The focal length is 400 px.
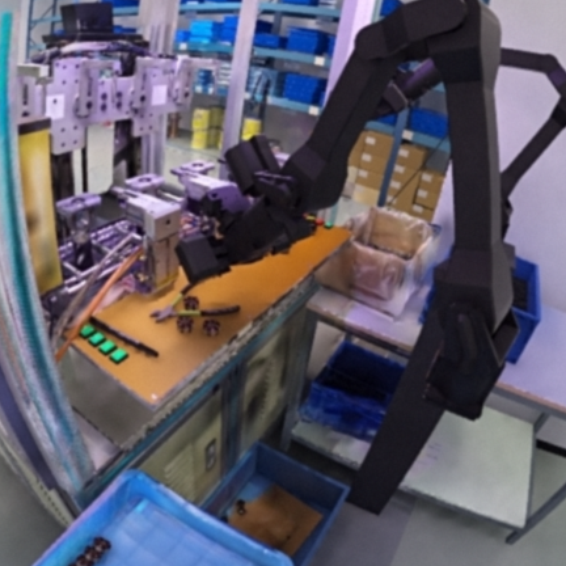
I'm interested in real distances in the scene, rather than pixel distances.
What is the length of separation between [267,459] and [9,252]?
116.4 centimetres

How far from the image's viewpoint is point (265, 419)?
1325 millimetres

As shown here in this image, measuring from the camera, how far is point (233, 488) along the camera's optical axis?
122.4 centimetres

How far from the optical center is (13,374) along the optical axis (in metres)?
0.38

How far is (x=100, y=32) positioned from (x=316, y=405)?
53.18 inches

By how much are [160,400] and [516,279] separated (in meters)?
1.20

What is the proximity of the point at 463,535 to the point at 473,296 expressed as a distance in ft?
4.42

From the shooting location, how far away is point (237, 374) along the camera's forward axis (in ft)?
3.13

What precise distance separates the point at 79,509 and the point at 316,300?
0.79m

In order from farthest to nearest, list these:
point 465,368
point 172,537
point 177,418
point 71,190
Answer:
point 71,190 → point 177,418 → point 172,537 → point 465,368

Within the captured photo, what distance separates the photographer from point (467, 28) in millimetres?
246

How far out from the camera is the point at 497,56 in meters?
0.28

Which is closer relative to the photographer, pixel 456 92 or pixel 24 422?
pixel 456 92

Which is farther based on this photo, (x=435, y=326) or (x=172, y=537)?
(x=435, y=326)

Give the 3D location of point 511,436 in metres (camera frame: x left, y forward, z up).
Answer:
(-0.943, 1.416, -0.663)

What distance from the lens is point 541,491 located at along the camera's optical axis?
131.6cm

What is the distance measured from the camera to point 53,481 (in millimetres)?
532

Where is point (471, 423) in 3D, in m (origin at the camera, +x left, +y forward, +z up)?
(-0.768, 1.477, -0.597)

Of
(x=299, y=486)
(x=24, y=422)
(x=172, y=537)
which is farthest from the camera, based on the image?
(x=299, y=486)

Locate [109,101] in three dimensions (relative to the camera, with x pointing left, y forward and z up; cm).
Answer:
(40.7, 80.3, 40.8)

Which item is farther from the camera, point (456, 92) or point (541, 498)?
point (541, 498)

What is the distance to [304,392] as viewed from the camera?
5.754 feet

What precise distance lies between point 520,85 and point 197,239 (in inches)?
45.37
